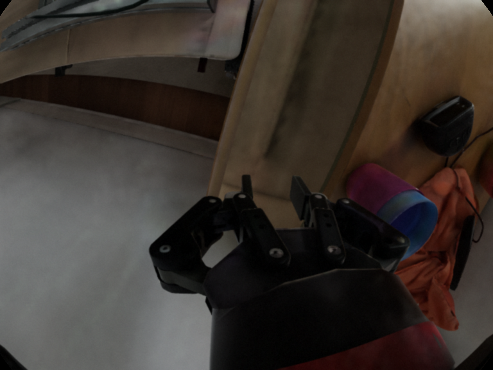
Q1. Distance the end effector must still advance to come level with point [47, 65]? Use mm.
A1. 82 mm

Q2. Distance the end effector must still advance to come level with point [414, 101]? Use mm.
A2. 38 mm

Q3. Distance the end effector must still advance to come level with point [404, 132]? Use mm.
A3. 41 mm

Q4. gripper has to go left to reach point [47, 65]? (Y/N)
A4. Y

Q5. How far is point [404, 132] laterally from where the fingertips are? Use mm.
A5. Right by 177 mm

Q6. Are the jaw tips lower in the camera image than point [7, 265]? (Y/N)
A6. N

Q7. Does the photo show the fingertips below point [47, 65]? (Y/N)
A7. Y

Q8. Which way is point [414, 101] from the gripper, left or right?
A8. Right

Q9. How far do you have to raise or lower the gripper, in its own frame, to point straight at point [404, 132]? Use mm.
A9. Up by 51 mm

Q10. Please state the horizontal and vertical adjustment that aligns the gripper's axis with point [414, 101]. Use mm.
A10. Right by 186 mm and up by 93 mm

